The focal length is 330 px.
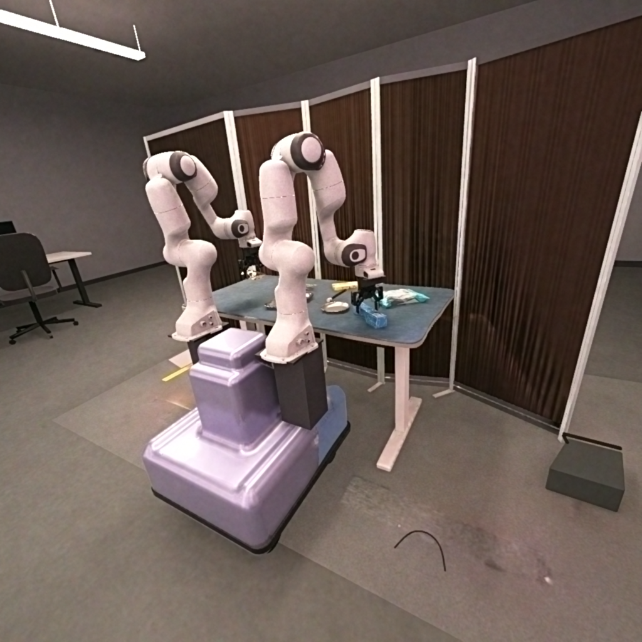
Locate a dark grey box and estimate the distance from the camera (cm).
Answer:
(595, 465), 137.7 cm

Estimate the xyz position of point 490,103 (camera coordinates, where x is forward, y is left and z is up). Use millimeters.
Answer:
(1506, -763, 978)

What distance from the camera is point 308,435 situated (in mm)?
1333

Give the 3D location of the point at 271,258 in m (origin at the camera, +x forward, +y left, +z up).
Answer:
(1.127, 0.168, 0.210)

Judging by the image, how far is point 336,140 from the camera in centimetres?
191.1

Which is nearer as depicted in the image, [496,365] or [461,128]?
[461,128]

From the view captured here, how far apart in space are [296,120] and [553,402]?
2.096 meters

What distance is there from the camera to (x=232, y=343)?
4.123ft

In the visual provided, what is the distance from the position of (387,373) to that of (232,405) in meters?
1.287

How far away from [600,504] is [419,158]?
1.721 meters

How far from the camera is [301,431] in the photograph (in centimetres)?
132.4

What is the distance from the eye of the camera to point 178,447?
1.316 m

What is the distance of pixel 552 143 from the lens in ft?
4.570

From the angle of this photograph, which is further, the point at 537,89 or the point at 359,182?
the point at 359,182

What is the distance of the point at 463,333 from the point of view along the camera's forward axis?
1945 millimetres

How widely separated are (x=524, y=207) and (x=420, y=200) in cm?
49.4

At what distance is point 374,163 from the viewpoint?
5.912 ft

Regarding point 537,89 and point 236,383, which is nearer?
point 236,383
